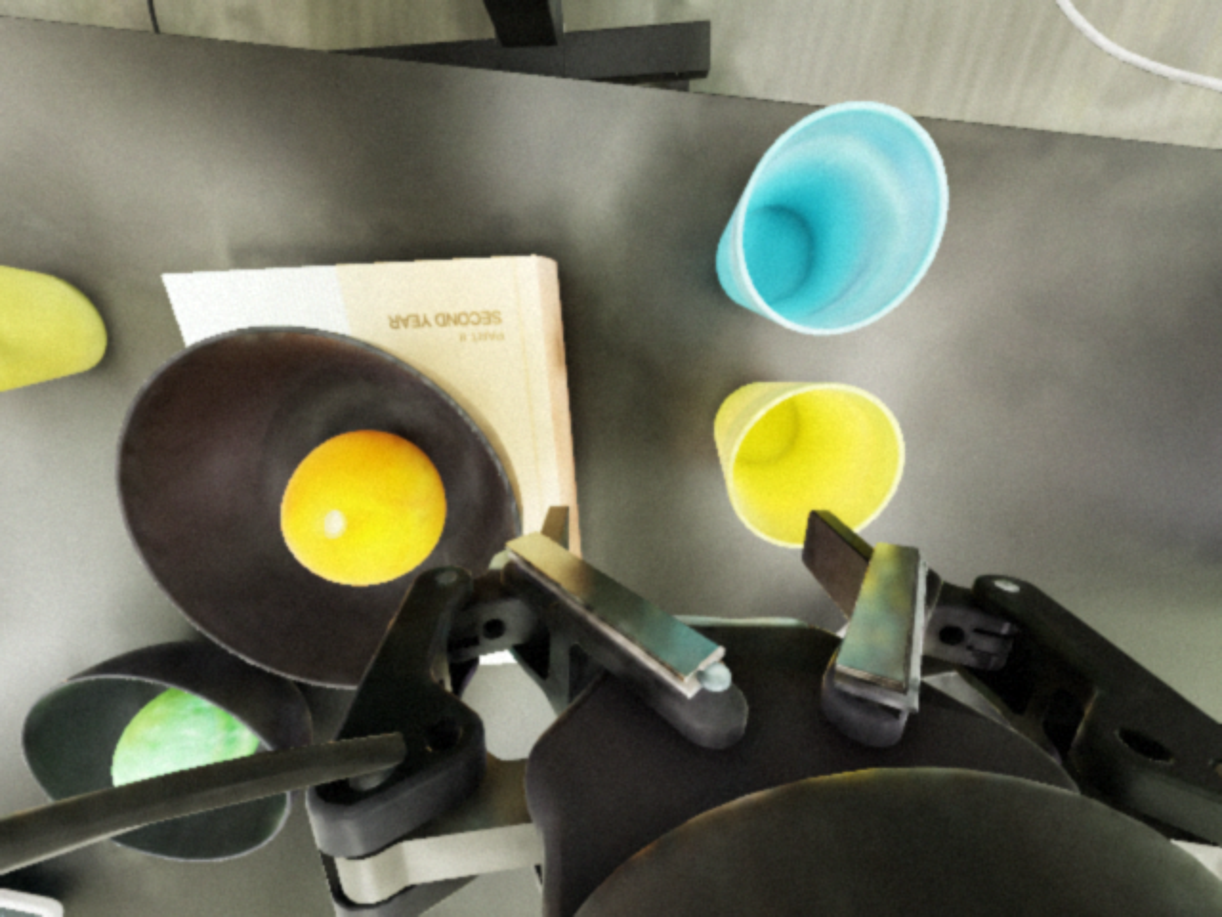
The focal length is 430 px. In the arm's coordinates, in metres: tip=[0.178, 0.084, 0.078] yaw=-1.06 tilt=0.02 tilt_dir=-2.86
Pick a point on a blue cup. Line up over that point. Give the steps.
Blue cup: pixel (879, 234)
Where the gripper would land: (655, 440)
Gap right in the picture ~ 0.090 m
Gap up in the picture ~ 0.111 m
Picture right, in the arm's axes = (cos(yaw), sin(yaw)) = (cos(-1.06), sin(-1.06)) = (0.489, -0.872)
Picture up, in the arm's axes = (-sin(yaw), cos(yaw)) = (0.872, 0.489)
Move = gap right * picture right + gap up * picture up = 0.090 * (0.489, -0.872) + 0.111 * (0.872, 0.489) = (0.141, -0.024) m
New position = tip + move = (0.178, 0.084) + (0.141, -0.024) = (0.319, 0.060) m
Distance to move = sqrt(0.141**2 + (-0.024)**2) = 0.143 m
Lined up before the move (within 0.02 m)? 0.143 >= 0.02, so no
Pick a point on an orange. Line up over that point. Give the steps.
Orange: pixel (348, 518)
Where the gripper would land: (655, 440)
Gap right in the picture ~ -0.141 m
Gap up in the picture ~ -0.009 m
Picture right, in the arm's axes = (cos(yaw), sin(yaw)) = (cos(-1.06), sin(-1.06)) = (0.489, -0.872)
Picture up, in the arm's axes = (-sin(yaw), cos(yaw)) = (0.872, 0.489)
Move = gap right * picture right + gap up * picture up = -0.141 * (0.489, -0.872) + (-0.009) * (0.872, 0.489) = (-0.077, 0.119) m
New position = tip + move = (0.178, 0.084) + (-0.077, 0.119) = (0.101, 0.203) m
Distance to move = sqrt((-0.077)**2 + 0.119**2) = 0.142 m
Lined up before the move (within 0.02 m)? 0.142 >= 0.02, so no
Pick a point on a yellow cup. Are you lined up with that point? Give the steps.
Yellow cup: pixel (799, 449)
Where the gripper would land: (655, 440)
Gap right in the picture ~ 0.089 m
Gap up in the picture ~ -0.001 m
Picture right, in the arm's axes = (cos(yaw), sin(yaw)) = (cos(-1.06), sin(-1.06)) = (0.489, -0.872)
Picture up, in the arm's axes = (-sin(yaw), cos(yaw)) = (0.872, 0.489)
Move = gap right * picture right + gap up * picture up = 0.089 * (0.489, -0.872) + (-0.001) * (0.872, 0.489) = (0.043, -0.078) m
New position = tip + move = (0.178, 0.084) + (0.043, -0.078) = (0.221, 0.006) m
Distance to move = sqrt(0.043**2 + (-0.078)**2) = 0.089 m
Lined up (within 0.02 m)? 0.089 >= 0.02, so no
